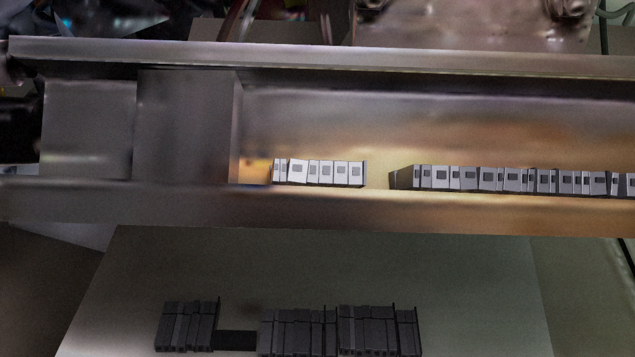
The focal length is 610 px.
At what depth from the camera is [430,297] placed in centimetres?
28.5

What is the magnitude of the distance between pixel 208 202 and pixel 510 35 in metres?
0.11

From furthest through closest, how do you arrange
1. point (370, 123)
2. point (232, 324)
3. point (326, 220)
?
point (232, 324)
point (370, 123)
point (326, 220)

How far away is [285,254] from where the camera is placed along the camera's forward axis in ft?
0.99

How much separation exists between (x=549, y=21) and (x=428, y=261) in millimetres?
144

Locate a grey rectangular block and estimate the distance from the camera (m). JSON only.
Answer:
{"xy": [598, 178], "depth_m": 0.144}

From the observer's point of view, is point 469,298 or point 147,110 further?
point 469,298

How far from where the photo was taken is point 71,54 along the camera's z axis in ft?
0.48

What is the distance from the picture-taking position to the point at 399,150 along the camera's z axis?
6.62 inches

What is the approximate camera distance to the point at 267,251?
0.30 m

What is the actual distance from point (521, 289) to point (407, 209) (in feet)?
0.56

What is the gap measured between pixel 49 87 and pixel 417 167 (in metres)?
0.10

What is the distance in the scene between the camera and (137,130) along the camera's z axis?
146 mm

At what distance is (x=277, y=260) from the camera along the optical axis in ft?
0.98

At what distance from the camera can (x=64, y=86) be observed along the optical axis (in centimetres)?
16.8

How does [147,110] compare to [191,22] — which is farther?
[191,22]

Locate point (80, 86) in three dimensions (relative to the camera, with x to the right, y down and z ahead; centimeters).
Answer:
(-6.5, -2.5, 16.8)

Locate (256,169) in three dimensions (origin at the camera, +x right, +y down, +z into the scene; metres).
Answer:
(-0.017, -0.002, 0.167)
